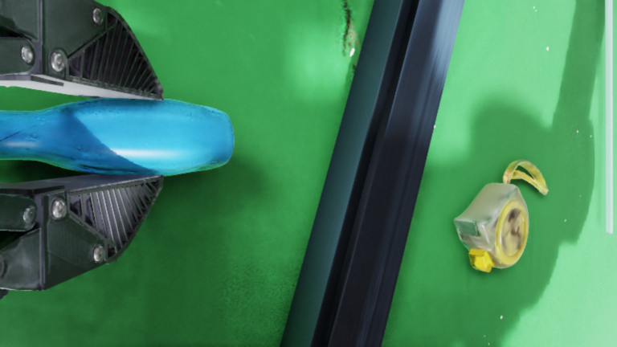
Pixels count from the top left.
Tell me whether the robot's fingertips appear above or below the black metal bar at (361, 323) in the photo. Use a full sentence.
In the photo, the robot's fingertips are above the black metal bar at (361, 323).
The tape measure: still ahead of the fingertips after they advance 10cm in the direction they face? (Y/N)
Y.
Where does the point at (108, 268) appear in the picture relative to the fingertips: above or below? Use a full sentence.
In the picture, the point at (108, 268) is below the fingertips.
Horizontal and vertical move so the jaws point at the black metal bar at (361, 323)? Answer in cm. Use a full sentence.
Centering the claw on the black metal bar at (361, 323) means moving it 8.3cm right and 10.2cm down.
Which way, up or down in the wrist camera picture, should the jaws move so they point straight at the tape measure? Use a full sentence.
In the wrist camera frame, the gripper points at the tape measure by going down.
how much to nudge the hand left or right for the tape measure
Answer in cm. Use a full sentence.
For the fingers to line up with the tape measure, the hand should shift 17.7cm right.
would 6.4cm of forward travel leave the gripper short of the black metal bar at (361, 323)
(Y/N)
Y.
